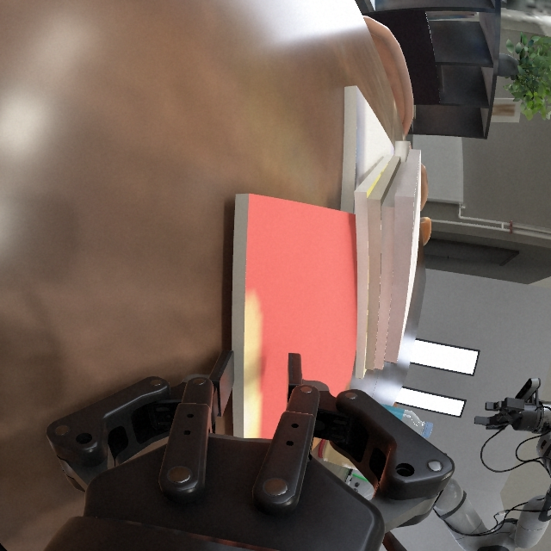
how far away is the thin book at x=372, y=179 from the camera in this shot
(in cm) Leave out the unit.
26.4
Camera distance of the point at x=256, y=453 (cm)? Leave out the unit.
7.7
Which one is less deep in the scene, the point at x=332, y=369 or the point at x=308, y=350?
point at x=308, y=350
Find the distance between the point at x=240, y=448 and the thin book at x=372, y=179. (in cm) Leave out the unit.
26.3
